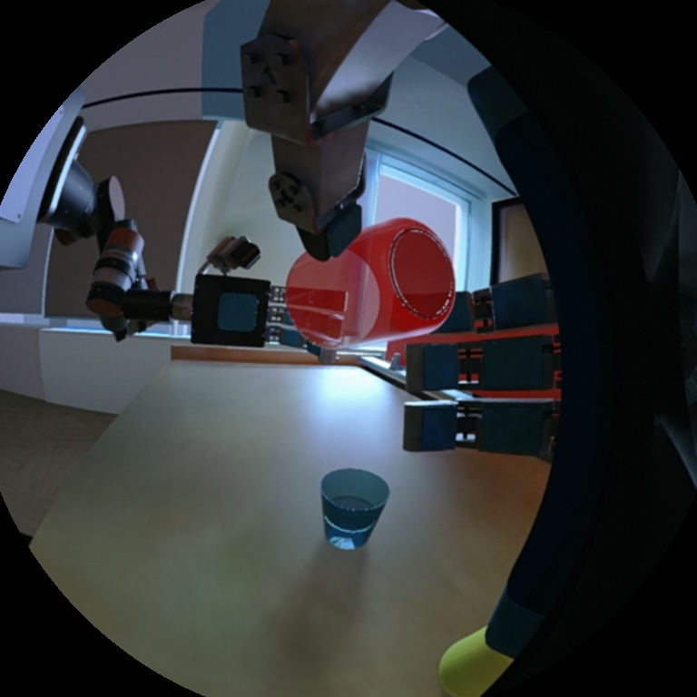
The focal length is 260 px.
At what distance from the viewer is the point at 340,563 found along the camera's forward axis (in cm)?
22.3

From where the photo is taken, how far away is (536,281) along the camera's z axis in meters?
0.10

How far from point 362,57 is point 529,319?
12.7cm

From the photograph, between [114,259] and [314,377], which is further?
[314,377]

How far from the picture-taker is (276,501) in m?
0.32

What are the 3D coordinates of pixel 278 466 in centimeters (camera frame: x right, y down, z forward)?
(-12.2, 20.4, 40.8)

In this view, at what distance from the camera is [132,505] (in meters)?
0.21

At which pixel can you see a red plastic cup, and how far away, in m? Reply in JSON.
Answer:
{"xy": [385, 283], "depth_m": 0.100}

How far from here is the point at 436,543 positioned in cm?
25.7

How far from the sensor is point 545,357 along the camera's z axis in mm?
96

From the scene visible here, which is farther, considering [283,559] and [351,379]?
[351,379]

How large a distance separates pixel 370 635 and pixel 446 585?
0.10 metres

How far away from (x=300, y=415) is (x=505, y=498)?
508 millimetres

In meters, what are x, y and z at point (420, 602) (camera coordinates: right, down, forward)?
(0.074, 0.260, 0.168)

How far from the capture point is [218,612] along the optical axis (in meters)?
0.13

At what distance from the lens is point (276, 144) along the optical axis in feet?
0.20

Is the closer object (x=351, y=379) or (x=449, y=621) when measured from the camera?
(x=449, y=621)

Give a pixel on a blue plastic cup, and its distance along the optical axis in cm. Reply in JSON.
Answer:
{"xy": [361, 499], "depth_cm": 29.2}

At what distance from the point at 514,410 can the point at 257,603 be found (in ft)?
0.90
